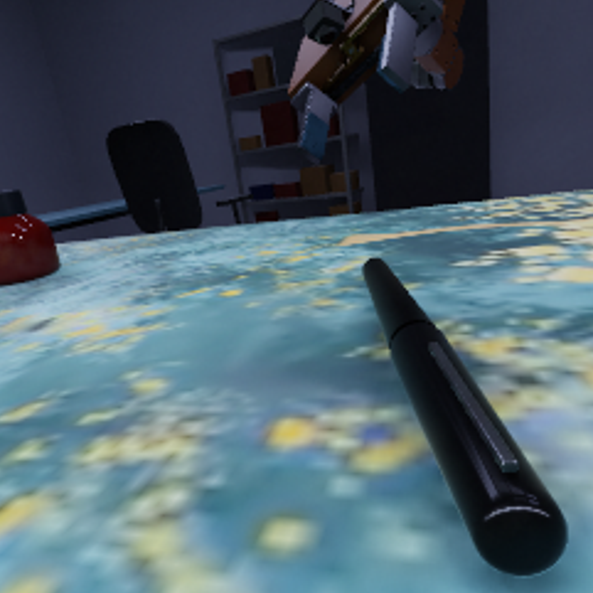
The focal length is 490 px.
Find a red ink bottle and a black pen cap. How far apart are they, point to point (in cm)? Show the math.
Red ink bottle: at (18, 262), depth ≈ 27.9 cm
Black pen cap: at (441, 380), depth ≈ 7.7 cm
Difference in the image plane ≈ 18.9 cm
Depth difference = 27.9 − 7.7 = 20.2 cm
Distance = √(difference in the image plane² + depth difference²) = √(18.9² + 20.2²) = 27.7 cm
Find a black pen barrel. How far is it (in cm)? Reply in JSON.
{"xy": [402, 311], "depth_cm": 11.2}
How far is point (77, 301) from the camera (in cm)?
22.0
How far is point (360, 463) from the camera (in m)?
0.08
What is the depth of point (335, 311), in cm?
15.7
